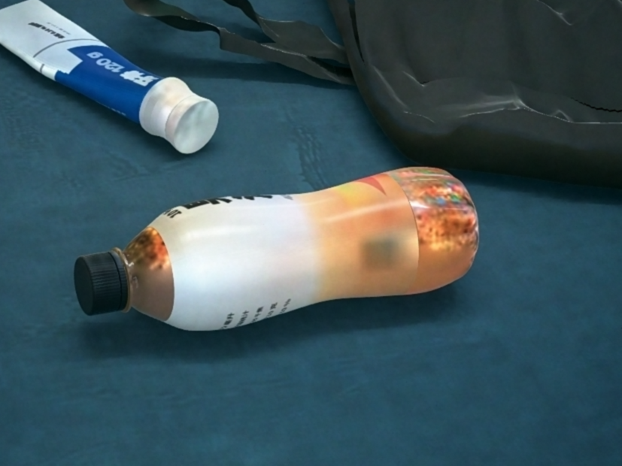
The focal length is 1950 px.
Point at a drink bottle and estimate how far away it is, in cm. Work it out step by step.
Pixel: (276, 273)
Opposite edges: (126, 278), (478, 221)
Apparent size = sqrt((478 - 126)^2 + (278 - 221)^2) = 357 px
Physical size ≈ 18.8 cm
Distance = focal length * physical size / apparent size = 1950 * 18.8 / 357 = 102.7 cm
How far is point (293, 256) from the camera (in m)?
0.971
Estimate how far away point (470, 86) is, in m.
1.180
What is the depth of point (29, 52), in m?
1.196
